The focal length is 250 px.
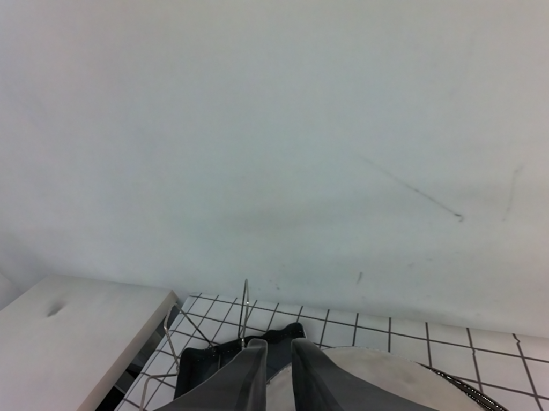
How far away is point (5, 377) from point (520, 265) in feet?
2.983

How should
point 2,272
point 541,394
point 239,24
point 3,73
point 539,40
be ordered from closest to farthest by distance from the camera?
point 539,40 → point 239,24 → point 541,394 → point 3,73 → point 2,272

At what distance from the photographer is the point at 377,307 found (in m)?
0.377

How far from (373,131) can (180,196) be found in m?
0.294

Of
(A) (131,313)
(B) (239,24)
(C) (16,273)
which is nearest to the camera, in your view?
(B) (239,24)

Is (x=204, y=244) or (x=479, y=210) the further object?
(x=204, y=244)

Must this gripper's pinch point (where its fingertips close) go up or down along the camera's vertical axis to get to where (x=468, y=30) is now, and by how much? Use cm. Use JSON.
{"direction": "up", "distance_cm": 18.2}

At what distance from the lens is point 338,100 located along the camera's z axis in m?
0.233

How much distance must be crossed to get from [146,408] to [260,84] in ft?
1.584

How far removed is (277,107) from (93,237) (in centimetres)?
57.2

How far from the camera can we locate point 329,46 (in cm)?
21.1

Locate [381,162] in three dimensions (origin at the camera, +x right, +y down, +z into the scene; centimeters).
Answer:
(10.9, -4.4, 25.1)

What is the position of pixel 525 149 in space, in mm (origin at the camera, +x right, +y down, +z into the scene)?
(208, -47, 204)

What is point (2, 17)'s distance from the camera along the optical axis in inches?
12.36

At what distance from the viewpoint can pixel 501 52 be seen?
0.583 feet

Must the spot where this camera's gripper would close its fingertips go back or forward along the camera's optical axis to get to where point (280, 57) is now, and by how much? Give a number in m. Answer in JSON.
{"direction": "forward", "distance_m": 0.142}

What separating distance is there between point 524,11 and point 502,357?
357 mm

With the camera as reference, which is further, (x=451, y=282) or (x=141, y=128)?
(x=141, y=128)

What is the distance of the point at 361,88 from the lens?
221 millimetres

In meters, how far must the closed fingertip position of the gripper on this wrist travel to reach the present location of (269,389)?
0.128

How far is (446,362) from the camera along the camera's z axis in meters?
0.311

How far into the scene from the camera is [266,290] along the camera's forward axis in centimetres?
45.6

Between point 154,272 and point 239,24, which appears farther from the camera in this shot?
point 154,272

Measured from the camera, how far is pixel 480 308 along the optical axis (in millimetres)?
311

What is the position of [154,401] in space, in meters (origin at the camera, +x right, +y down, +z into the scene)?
(-0.185, 0.301, 0.378)

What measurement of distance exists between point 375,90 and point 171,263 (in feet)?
1.596

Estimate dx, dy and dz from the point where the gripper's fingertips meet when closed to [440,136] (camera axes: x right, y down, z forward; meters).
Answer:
(0.146, -0.118, 0.134)
